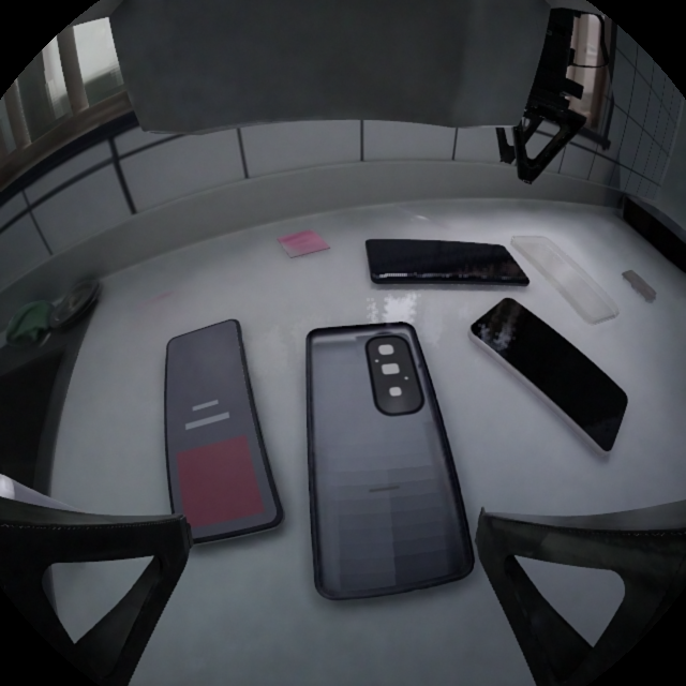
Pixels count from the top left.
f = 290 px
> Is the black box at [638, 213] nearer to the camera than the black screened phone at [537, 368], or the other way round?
The black screened phone is nearer the lens.
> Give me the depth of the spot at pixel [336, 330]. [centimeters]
Its depth is about 20.5 cm.
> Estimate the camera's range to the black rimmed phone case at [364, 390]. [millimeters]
Somewhere near 178 mm.
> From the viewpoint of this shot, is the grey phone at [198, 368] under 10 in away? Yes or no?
Yes.
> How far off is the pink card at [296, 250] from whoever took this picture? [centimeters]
I'd say 28.9 cm.
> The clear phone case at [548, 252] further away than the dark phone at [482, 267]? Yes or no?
Yes.
